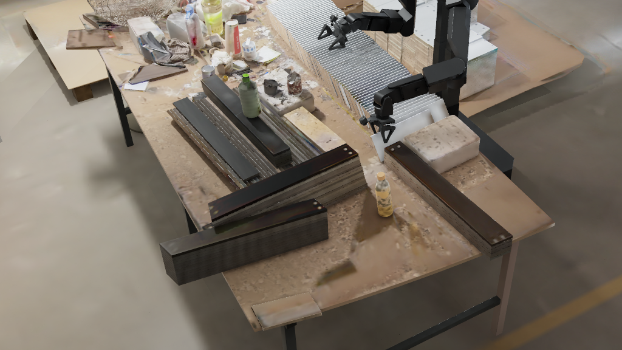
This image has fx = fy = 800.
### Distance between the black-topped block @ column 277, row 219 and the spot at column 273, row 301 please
Around 0.30 meters.

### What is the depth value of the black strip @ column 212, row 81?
Maybe 3.63 meters.

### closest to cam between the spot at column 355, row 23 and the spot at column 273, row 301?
I'd say the spot at column 273, row 301.

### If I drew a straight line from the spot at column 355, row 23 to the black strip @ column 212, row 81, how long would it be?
0.71 meters or so.

